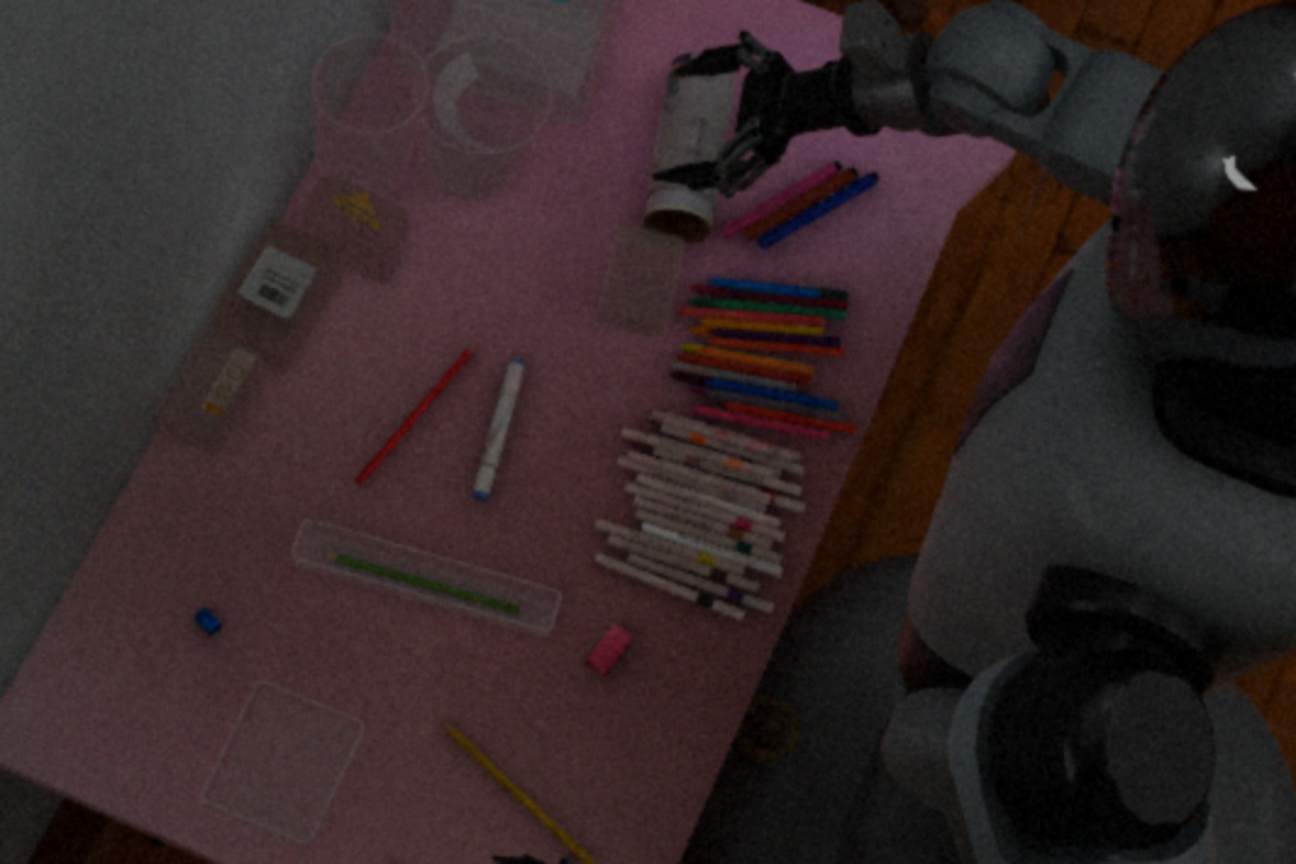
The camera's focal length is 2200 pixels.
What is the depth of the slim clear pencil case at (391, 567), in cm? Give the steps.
Actual span ≈ 22.6 cm
Edges: (295, 540), (556, 615)
Span in the image = √((556 - 295)² + (615 - 540)²) = 272 px
Depth = focal length × actual span / span in the image = 2200 × 22.6 / 272 = 182.8 cm
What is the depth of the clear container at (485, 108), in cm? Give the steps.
Actual span ≈ 14.8 cm
Edges: (476, 199), (494, 34)
Span in the image = √((494 - 476)² + (199 - 34)²) = 166 px
Depth = focal length × actual span / span in the image = 2200 × 14.8 / 166 = 196.1 cm
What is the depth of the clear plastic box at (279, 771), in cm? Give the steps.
Actual span ≈ 11.1 cm
Edges: (254, 829), (311, 700)
Span in the image = √((311 - 254)² + (829 - 700)²) = 141 px
Depth = focal length × actual span / span in the image = 2200 × 11.1 / 141 = 173.2 cm
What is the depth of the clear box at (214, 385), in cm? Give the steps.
Actual span ≈ 10.1 cm
Edges: (181, 446), (239, 341)
Span in the image = √((239 - 181)² + (446 - 341)²) = 120 px
Depth = focal length × actual span / span in the image = 2200 × 10.1 / 120 = 185.2 cm
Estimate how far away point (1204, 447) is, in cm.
111.1
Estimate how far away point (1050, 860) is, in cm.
112.2
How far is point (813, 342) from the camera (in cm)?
192.4
